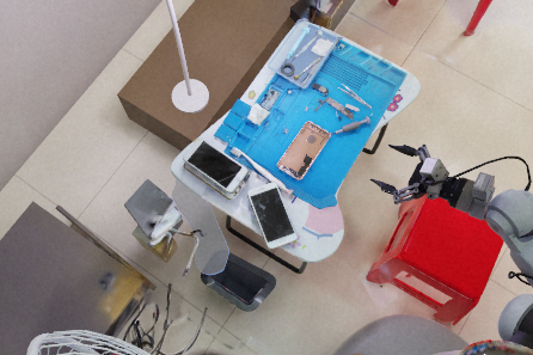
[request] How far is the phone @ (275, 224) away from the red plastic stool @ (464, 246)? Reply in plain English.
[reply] Roughly 0.56 metres in a straight line.
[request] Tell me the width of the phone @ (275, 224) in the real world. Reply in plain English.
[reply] About 0.08 metres across.
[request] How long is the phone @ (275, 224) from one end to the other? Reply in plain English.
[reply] I'd guess 0.16 metres.
